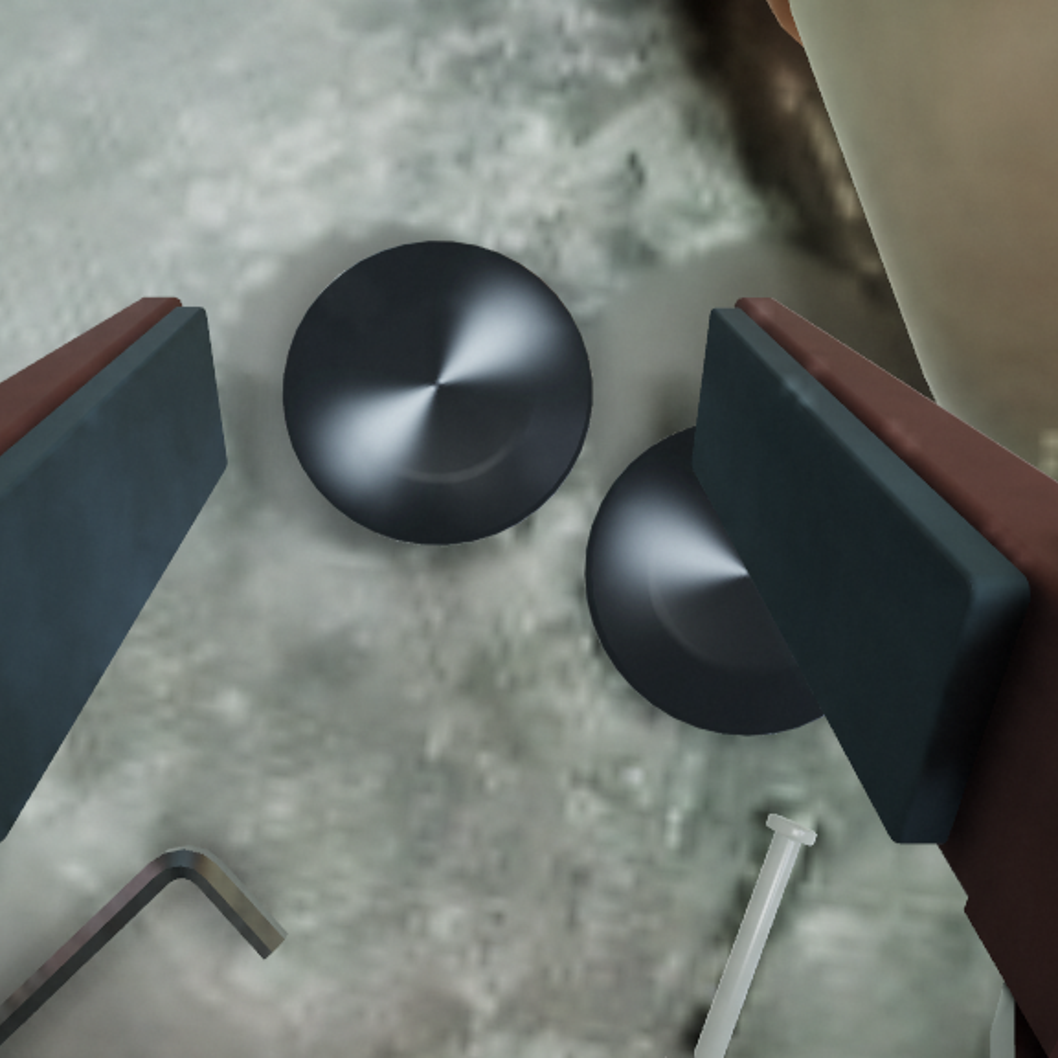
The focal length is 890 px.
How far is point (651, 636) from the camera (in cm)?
12.9
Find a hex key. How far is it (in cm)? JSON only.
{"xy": [213, 882], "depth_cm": 12.5}
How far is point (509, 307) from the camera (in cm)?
13.4
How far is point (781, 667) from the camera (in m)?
0.128
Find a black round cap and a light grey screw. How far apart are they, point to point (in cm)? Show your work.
Black round cap: pixel (414, 333), depth ~ 13.2 cm
Light grey screw: pixel (735, 976), depth ~ 12.4 cm
Gap across the image ~ 10.2 cm
Depth gap = 13.2 - 12.4 = 0.8 cm
Straight-line distance = sqrt(gap across the image**2 + depth gap**2) = sqrt(10.2**2 + 0.8**2) = 10.2 cm
